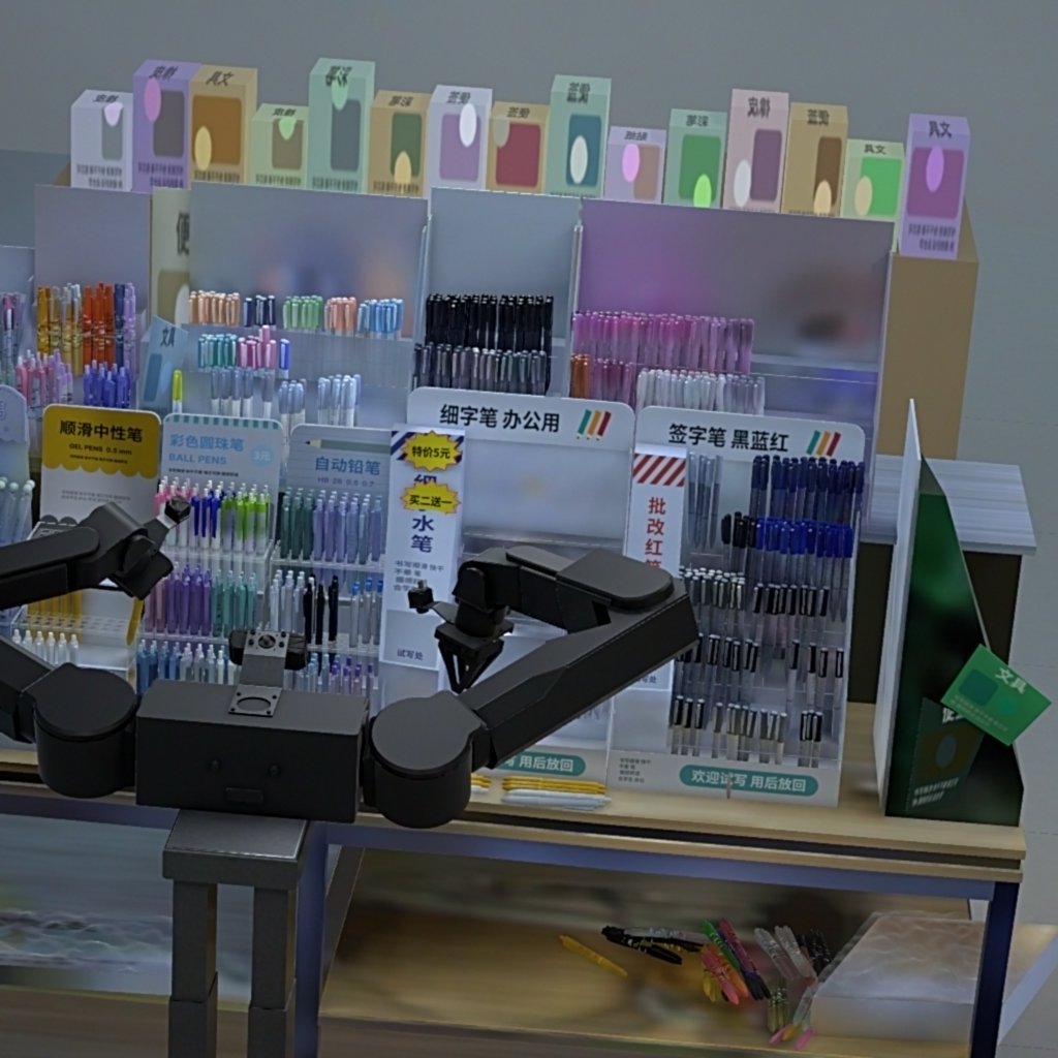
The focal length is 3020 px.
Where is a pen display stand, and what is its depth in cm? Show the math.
Position in the image: (767, 708)
Edges: (722, 797), (753, 415)
Apparent size = sqrt((753 - 722)^2 + (797 - 415)^2) = 383 px
Real size ≈ 53.3 cm
Depth = focal length * real size / apparent size = 3020 * 53.3 / 383 = 420.3 cm
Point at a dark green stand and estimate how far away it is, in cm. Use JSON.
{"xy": [940, 774], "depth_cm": 414.2}
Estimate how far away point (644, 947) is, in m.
4.47
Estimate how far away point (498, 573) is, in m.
3.92
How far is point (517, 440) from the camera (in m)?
4.24
